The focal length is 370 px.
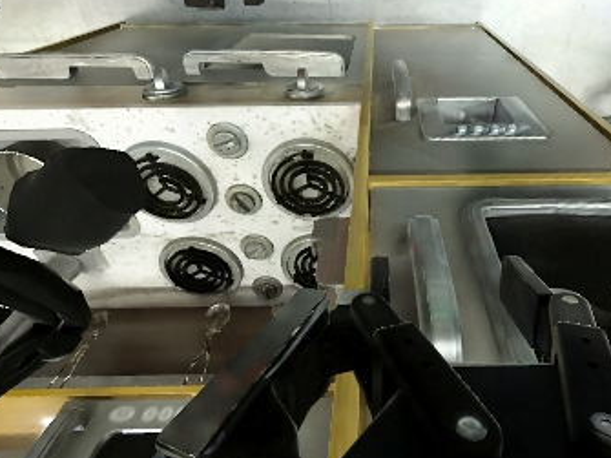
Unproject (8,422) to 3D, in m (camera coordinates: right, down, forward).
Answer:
(-0.323, 0.218, 0.538)

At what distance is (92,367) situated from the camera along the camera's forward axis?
27.64 inches

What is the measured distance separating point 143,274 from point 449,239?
1.976ft

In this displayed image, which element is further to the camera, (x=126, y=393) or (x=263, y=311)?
(x=263, y=311)

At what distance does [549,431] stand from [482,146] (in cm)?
33.4

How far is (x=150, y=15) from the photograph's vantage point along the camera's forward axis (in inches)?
38.84

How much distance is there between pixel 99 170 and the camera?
70mm

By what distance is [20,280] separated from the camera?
0.075 metres

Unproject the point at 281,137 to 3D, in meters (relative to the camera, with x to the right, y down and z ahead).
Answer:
(-0.020, -0.124, 0.504)

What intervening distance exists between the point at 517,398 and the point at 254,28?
96.0 cm

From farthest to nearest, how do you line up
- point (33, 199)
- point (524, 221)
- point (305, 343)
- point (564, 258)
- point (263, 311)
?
point (263, 311) → point (524, 221) → point (564, 258) → point (305, 343) → point (33, 199)

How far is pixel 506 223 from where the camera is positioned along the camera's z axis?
249mm

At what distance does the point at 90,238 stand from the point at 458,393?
74 mm

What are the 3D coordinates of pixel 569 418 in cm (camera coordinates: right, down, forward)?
(5.3, 3.7, 6.6)

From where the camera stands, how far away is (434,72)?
0.548 metres

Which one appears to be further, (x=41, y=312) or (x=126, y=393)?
(x=126, y=393)

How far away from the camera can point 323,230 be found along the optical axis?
0.975 ft

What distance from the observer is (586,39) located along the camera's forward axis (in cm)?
78.2

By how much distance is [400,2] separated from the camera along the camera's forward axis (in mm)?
835

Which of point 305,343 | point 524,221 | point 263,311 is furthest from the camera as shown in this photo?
point 263,311

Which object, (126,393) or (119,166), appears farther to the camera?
(126,393)

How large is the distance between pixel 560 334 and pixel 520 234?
17.8cm

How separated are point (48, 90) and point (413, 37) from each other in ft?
2.111
